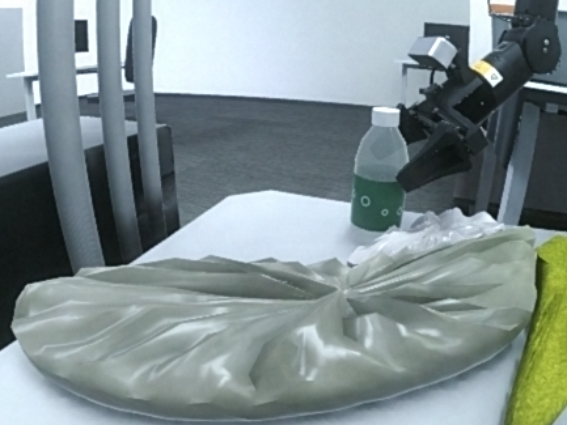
- Which one is more distant from the lens: the yellow towel at (561, 311) or the spot at (182, 378)?
- Depth comparison of the yellow towel at (561, 311) and the spot at (182, 378): the farther is the yellow towel at (561, 311).
- What's the range from the camera to the spot at (513, 90) in centimeters?
- The spot at (513, 90) lies at roughly 34 centimetres from the camera.
- Depth estimate for the spot at (512, 208), please. Report lengths in centimeters.
- In camera coordinates, the spot at (512, 208) has a depth of 89 centimetres.
- Can you see whether the spot at (451, 46) or the spot at (290, 341) is farther from the camera?
- From the camera's viewpoint, the farther of the spot at (451, 46) and the spot at (290, 341) is the spot at (451, 46).
- Depth estimate for the spot at (402, 192), please. Report lengths in centimeters.
- The z-distance from the camera to the spot at (402, 192) is 39 centimetres.
- please estimate depth for the spot at (136, 402)
Report lengths in centimeters.
- From the viewpoint of this photo, the spot at (136, 402) is 19 centimetres away.
